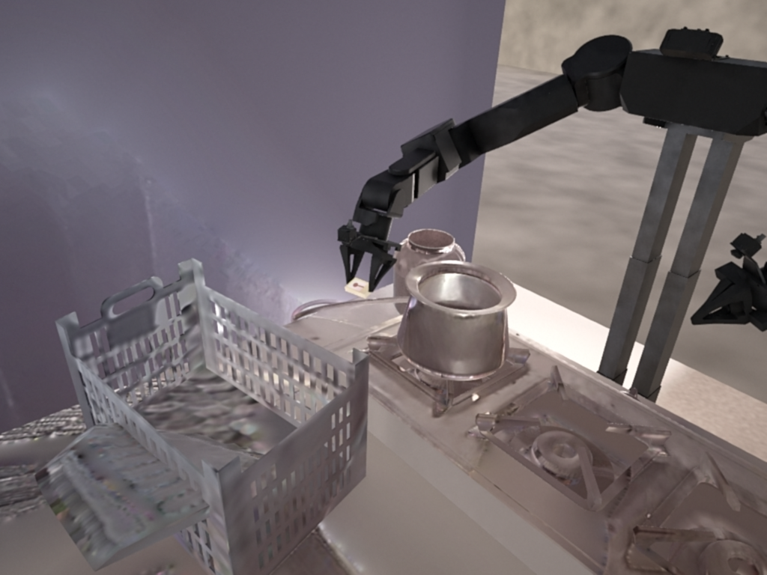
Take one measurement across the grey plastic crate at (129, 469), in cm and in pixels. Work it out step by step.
Actual size: about 43.4 cm
Endpoints: (82, 413), (367, 421)
Size in pixels = sqrt((367 - 82)^2 + (421 - 413)^2) = 285 px
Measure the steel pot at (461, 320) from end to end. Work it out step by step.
Actual size: about 15.6 cm
Endpoints: (403, 313), (508, 327)
Size in pixels = sqrt((508 - 403)^2 + (327 - 313)^2) = 106 px
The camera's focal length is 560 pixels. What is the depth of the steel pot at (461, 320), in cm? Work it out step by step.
Depth = focal length * actual size / size in pixels = 560 * 15.6 / 106 = 82.4 cm
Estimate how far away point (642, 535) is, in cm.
62.3
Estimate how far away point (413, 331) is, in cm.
82.9
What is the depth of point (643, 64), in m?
1.09
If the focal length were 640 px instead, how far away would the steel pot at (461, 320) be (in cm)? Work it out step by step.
Depth = focal length * actual size / size in pixels = 640 * 15.6 / 106 = 94.2 cm
